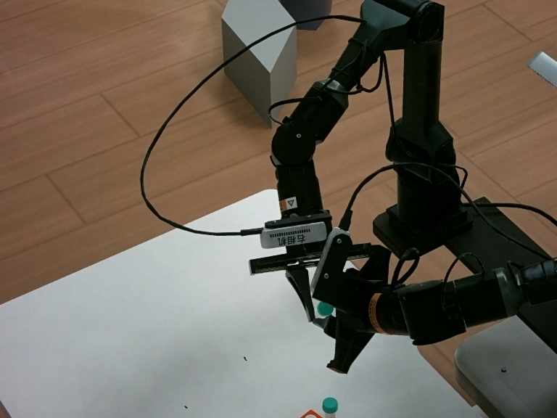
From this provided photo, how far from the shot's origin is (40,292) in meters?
2.354

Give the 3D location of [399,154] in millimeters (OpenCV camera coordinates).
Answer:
(184, -82, 2273)

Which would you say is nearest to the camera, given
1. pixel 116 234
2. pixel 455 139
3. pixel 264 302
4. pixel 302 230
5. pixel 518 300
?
pixel 518 300

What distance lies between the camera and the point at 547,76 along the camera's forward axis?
6.225 ft

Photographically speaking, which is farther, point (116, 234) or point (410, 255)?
point (116, 234)

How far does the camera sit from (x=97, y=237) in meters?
3.570

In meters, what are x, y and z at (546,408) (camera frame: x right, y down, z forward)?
(0.430, 0.320, 2.407)

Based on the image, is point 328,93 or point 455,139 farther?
point 455,139

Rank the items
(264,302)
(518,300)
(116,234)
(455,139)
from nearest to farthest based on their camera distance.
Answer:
(518,300) → (264,302) → (116,234) → (455,139)

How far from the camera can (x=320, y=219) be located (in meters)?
1.918

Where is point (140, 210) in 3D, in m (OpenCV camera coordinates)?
(-0.336, 0.003, 3.642)

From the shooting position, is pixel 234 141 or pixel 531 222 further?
pixel 234 141

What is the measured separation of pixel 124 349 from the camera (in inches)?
88.91

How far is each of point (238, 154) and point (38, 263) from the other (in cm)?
60.8

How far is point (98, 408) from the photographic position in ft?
7.119

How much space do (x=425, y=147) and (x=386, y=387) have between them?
14.20 inches

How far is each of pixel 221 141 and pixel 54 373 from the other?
5.496 ft

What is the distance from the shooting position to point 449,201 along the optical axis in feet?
7.673

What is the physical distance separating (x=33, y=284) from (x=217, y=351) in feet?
4.236

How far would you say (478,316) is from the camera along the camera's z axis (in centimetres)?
168.6

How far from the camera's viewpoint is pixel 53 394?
2193mm

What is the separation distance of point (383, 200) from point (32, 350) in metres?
1.542

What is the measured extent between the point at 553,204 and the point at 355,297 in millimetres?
1924
